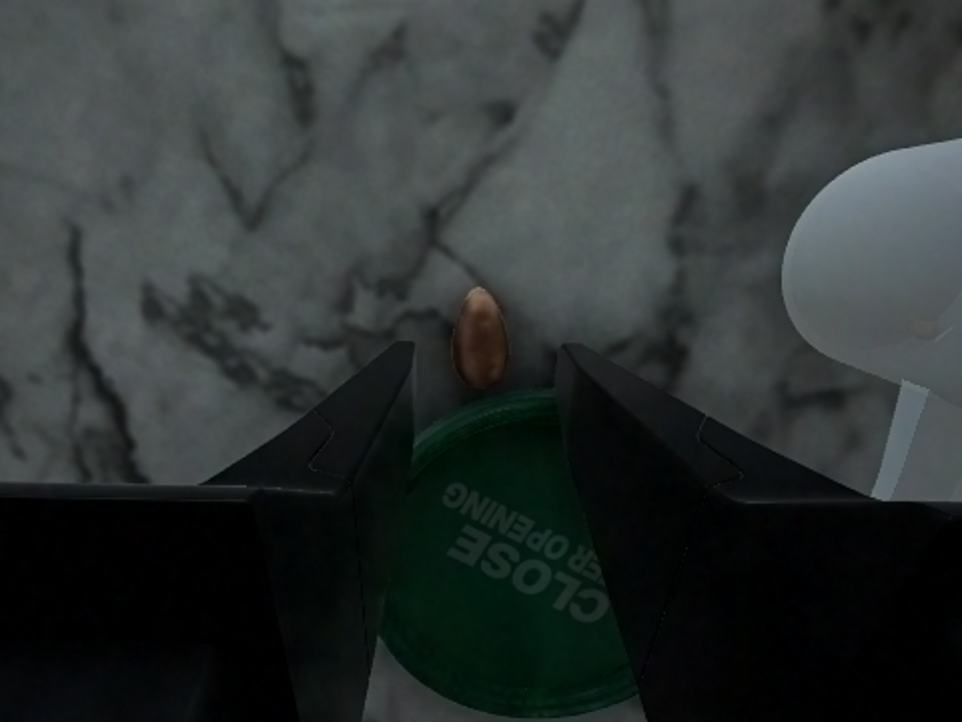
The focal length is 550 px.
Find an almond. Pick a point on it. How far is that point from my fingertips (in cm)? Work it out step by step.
Where the fingertips would meet: pixel (485, 366), depth ≈ 10.9 cm
Almond: pixel (473, 337), depth ≈ 11.7 cm
Ahead = object depth - fingertip depth = 11.7 - 10.9 = 0.8 cm
Right of the fingertips ≈ -0.2 cm
Down from the fingertips ≈ -0.6 cm
Straight-line distance = √(ahead² + right² + down²) = √(0.8² + (-0.2)² + (-0.6)²) = 1.0 cm
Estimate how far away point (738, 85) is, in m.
0.111
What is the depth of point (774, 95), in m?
0.111
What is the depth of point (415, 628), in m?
0.138
